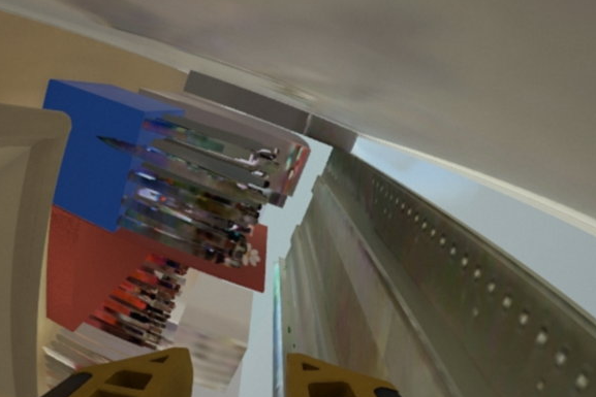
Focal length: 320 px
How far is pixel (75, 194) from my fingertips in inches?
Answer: 7.0 in
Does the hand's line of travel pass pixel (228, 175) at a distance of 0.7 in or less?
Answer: No
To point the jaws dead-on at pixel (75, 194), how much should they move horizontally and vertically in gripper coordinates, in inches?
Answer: Left: 5.1 in and up: 0.9 in
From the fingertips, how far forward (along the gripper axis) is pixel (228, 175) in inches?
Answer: 5.8 in
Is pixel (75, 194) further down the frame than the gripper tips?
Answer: No
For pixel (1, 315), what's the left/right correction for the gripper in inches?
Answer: Left: 4.6 in
